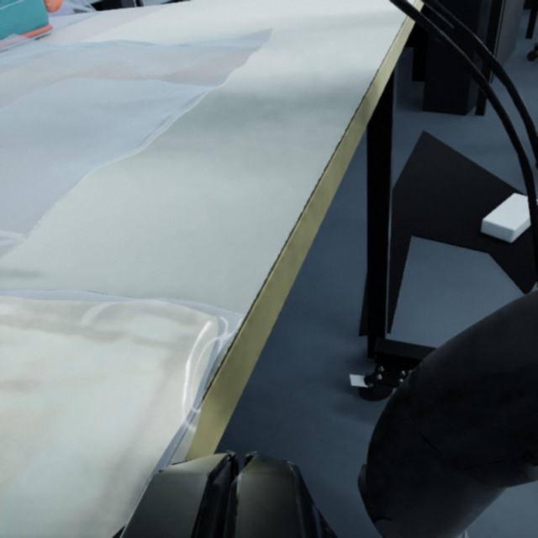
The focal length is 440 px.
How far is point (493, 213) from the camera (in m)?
1.354
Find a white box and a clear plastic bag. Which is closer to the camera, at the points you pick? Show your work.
White box: pixel (507, 225), depth ~ 129.8 cm
Clear plastic bag: pixel (80, 128), depth ~ 22.8 cm
Comparison: 22.8 < 129.8
Answer: clear plastic bag
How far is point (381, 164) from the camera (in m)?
0.738
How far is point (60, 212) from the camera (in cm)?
19.1
